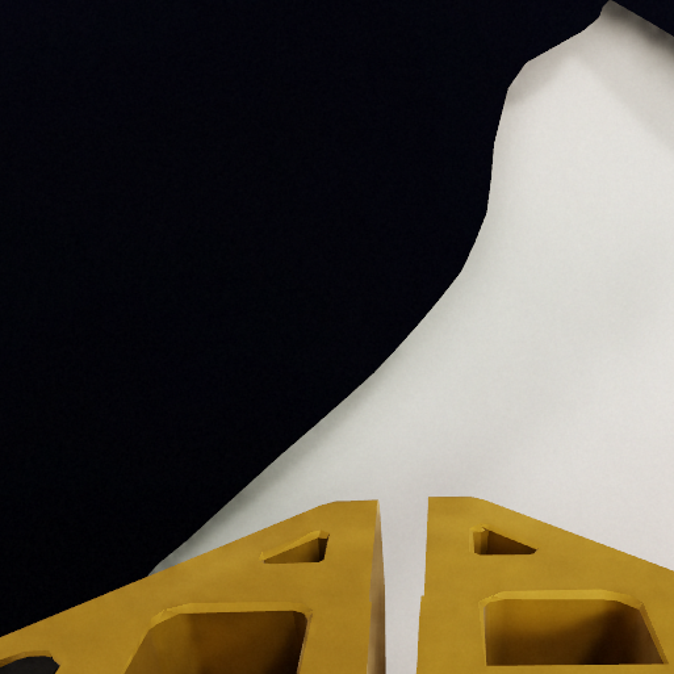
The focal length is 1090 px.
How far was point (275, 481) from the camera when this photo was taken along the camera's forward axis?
14.6 cm

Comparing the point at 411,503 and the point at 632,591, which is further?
the point at 411,503

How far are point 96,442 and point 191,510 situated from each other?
0.015 meters

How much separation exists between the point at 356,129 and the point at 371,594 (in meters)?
0.063

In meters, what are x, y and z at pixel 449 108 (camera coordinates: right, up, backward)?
(0.013, 0.026, -0.123)

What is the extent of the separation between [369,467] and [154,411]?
0.098ft

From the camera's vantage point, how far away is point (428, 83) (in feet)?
0.403

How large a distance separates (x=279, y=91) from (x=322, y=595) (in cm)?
6.8

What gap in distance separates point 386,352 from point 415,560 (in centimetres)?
3.7

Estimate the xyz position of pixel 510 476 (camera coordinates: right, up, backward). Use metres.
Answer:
(0.023, -0.019, -0.146)

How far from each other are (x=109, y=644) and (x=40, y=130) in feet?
0.246

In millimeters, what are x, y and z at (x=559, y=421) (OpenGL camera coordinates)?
(30, -11, -143)

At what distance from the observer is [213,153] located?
0.127m

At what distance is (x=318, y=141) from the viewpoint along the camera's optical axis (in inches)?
4.93

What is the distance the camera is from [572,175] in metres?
0.132

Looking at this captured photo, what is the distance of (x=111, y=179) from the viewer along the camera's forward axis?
5.10 inches

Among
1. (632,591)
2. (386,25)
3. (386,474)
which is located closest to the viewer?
(632,591)

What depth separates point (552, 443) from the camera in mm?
144

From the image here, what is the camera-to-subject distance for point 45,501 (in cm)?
14.0

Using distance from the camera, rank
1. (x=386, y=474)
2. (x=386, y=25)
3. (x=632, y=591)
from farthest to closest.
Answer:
(x=386, y=474) → (x=386, y=25) → (x=632, y=591)

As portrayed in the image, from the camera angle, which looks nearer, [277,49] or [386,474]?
[277,49]

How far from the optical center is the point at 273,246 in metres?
0.128
